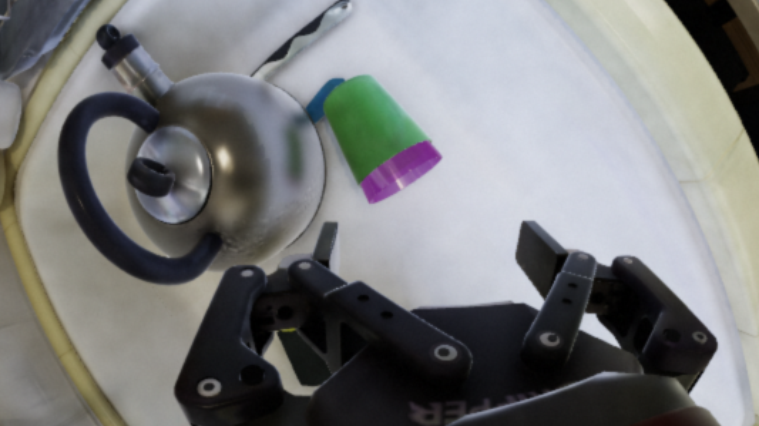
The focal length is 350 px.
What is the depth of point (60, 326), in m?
0.22
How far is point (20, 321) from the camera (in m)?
0.19
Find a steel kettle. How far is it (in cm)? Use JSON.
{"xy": [239, 222], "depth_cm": 24.2}
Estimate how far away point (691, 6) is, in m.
0.72
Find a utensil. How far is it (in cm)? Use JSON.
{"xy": [281, 57], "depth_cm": 35.3}
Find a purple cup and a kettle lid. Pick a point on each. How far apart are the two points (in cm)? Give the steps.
Purple cup: at (400, 174), depth: about 26.7 cm
Kettle lid: at (165, 163), depth: about 22.2 cm
Gap across the image: about 17.1 cm
Depth gap = 26.7 - 22.2 = 4.5 cm
Distance = sqrt(gap across the image^2 + depth gap^2) = sqrt(17.1^2 + 4.5^2) = 17.7 cm
